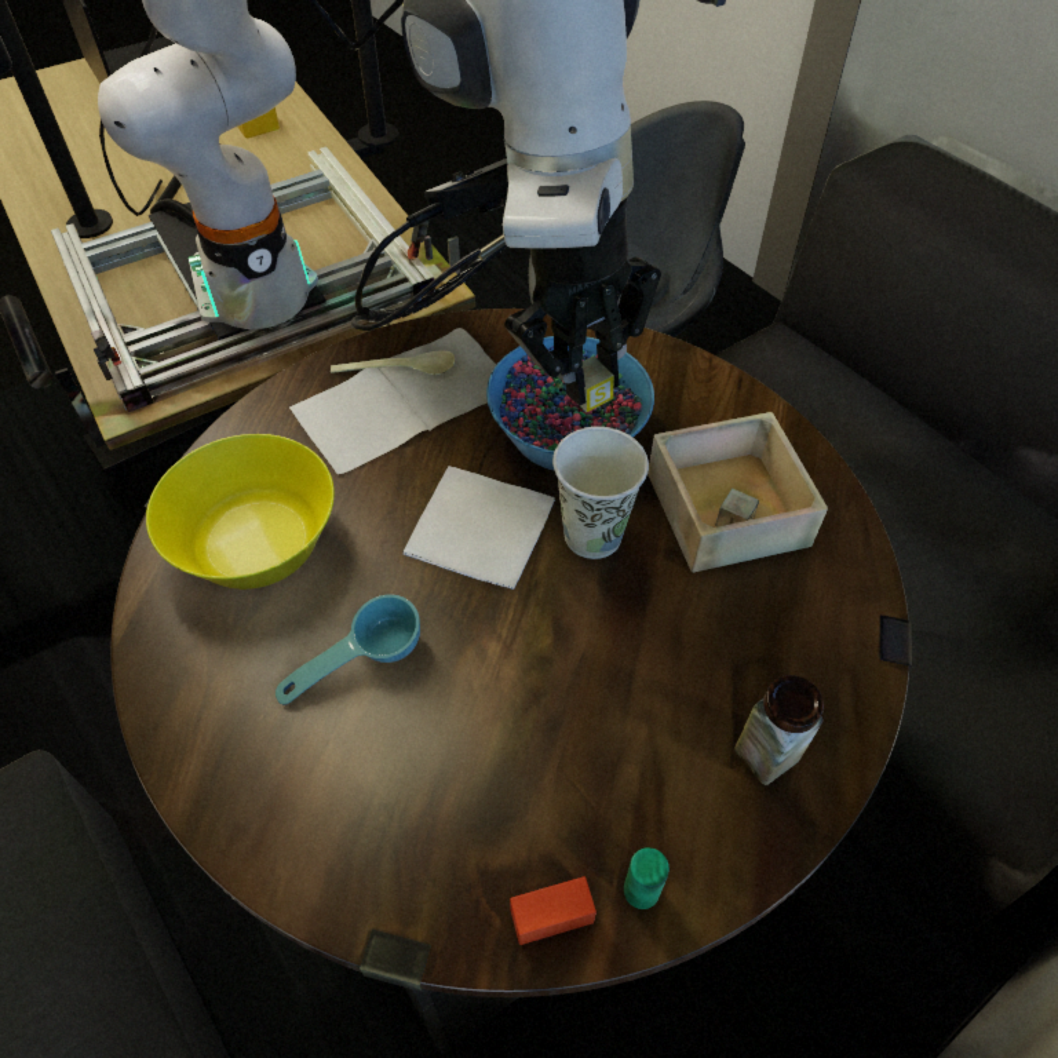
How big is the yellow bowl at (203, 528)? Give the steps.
Real size ≈ 16.0 cm
Opposite edges: (162, 477), (319, 536)
Size in pixels = √((319 − 162)² + (536 − 477)²) = 168 px
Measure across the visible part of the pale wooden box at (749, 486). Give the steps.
Real size ≈ 14.6 cm
Opposite edges: (662, 505), (808, 474)
Size in pixels = √((808 − 662)² + (505 − 474)²) = 149 px
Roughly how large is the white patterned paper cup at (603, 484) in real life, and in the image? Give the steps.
Real size ≈ 12.7 cm
Opposite edges: (594, 427), (614, 550)
Size in pixels = √((614 − 594)² + (550 − 427)²) = 125 px
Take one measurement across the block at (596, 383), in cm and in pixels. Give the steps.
Real size ≈ 3.8 cm
Opposite edges: (596, 406), (598, 360)
Size in pixels = √((598 − 596)² + (406 − 360)²) = 46 px
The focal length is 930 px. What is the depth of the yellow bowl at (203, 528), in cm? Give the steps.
Distance = focal length × real size ÷ size in pixels = 930 × 16.0 ÷ 168 = 88.6 cm
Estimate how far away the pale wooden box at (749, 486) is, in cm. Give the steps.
Distance = focal length × real size ÷ size in pixels = 930 × 14.6 ÷ 149 = 91.1 cm
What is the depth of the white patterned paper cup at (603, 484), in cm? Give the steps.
Distance = focal length × real size ÷ size in pixels = 930 × 12.7 ÷ 125 = 94.5 cm
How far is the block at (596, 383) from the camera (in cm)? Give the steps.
Distance = focal length × real size ÷ size in pixels = 930 × 3.8 ÷ 46 = 76.8 cm
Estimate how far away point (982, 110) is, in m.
2.01
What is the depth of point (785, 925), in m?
1.69
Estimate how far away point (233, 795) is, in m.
0.78
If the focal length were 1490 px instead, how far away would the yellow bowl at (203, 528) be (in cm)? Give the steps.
Distance = focal length × real size ÷ size in pixels = 1490 × 16.0 ÷ 168 = 141.9 cm
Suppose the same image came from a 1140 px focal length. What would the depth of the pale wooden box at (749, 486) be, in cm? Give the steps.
Distance = focal length × real size ÷ size in pixels = 1140 × 14.6 ÷ 149 = 111.7 cm
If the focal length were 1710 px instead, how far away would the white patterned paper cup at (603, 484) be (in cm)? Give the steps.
Distance = focal length × real size ÷ size in pixels = 1710 × 12.7 ÷ 125 = 173.7 cm
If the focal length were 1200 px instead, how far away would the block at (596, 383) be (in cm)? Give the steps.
Distance = focal length × real size ÷ size in pixels = 1200 × 3.8 ÷ 46 = 99.1 cm
